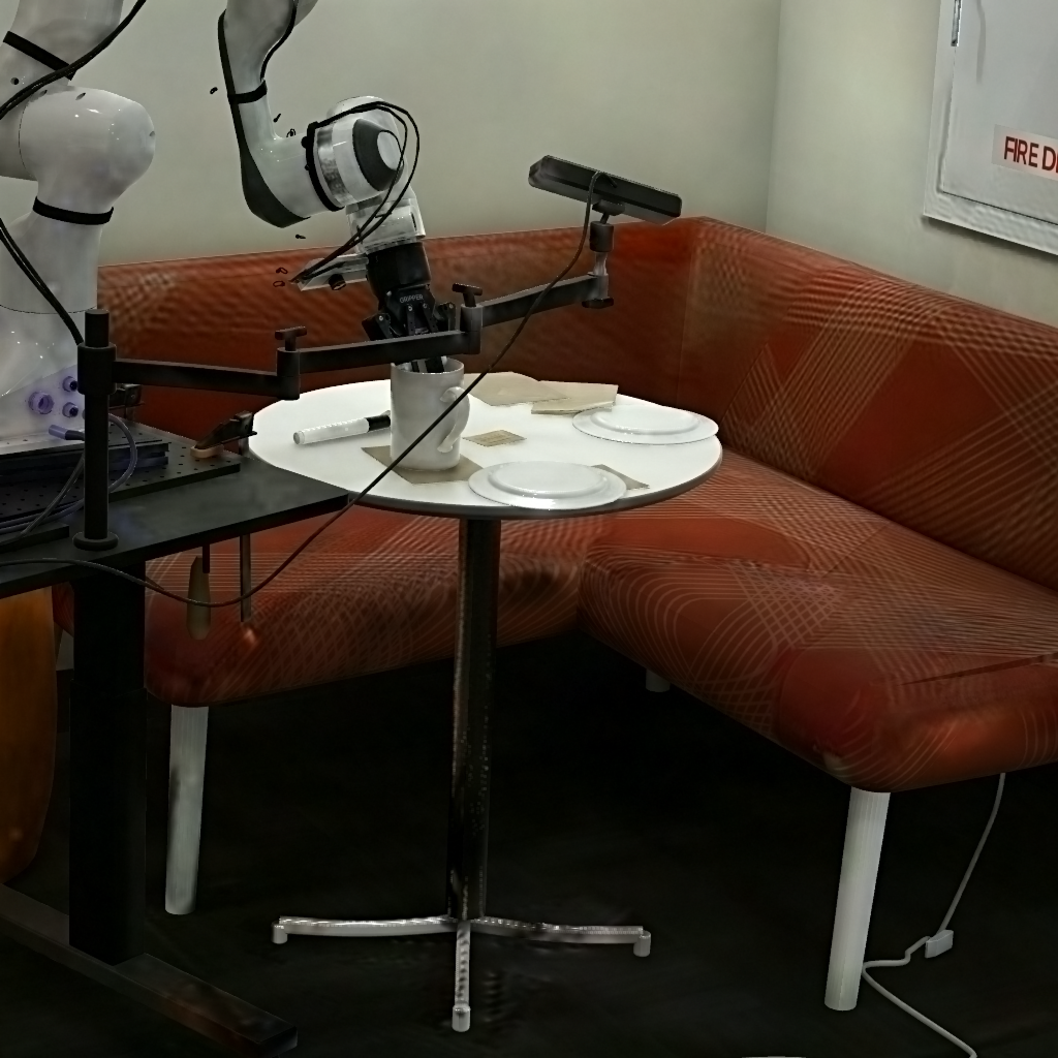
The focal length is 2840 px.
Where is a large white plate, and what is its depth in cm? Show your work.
Position in the image: (693, 427)
Opposite edges: (572, 419), (717, 429)
Span in pixels = sqrt((717 - 572)^2 + (429 - 419)^2) = 145 px
Actual span ≈ 18.8 cm
Depth = focal length * actual span / span in pixels = 2840 * 18.8 / 145 = 368.2 cm
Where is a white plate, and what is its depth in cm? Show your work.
Position in the image: (589, 481)
Opposite edges: (469, 485), (625, 485)
Span in pixels = 625 - 469 = 156 px
Actual span ≈ 18.8 cm
Depth = focal length * actual span / span in pixels = 2840 * 18.8 / 156 = 342.3 cm
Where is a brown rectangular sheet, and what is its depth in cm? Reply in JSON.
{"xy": [423, 479], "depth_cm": 338.8}
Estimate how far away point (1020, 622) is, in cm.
381.8
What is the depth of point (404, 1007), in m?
3.63
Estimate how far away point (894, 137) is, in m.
4.57
